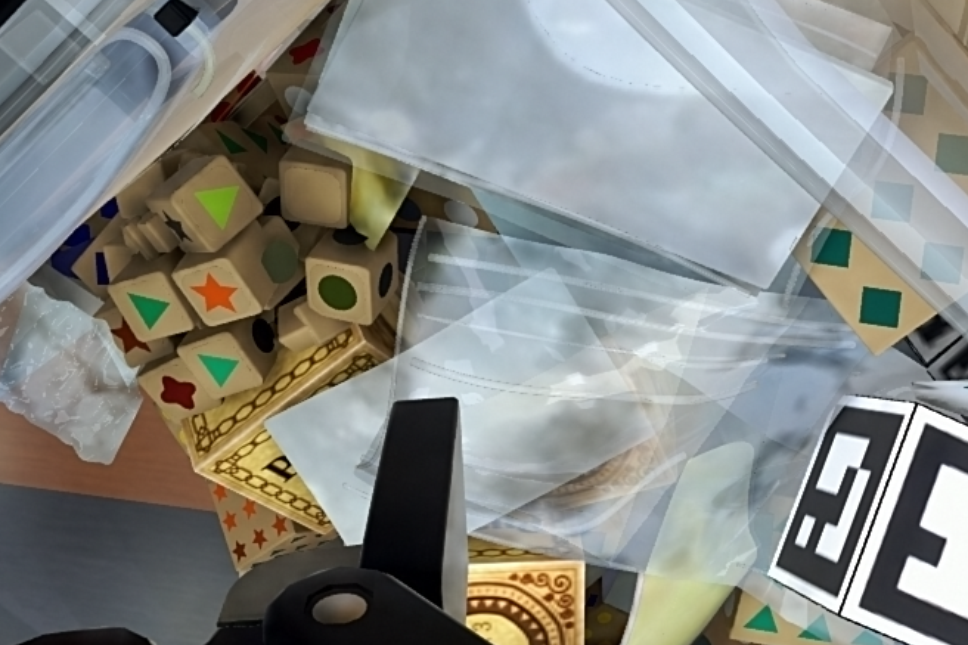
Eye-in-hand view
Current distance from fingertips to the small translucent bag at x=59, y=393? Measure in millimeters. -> 256 mm
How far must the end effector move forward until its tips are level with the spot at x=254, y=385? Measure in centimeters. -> 19.1 cm
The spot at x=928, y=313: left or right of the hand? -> right
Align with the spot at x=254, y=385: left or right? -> left
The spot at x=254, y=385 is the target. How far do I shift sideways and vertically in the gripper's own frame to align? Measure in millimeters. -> left 110 mm, down 84 mm
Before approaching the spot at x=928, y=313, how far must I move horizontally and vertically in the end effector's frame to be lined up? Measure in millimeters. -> right 57 mm, down 49 mm
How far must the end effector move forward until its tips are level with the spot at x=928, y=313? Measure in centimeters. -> 15.0 cm
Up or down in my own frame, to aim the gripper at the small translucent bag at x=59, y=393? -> down
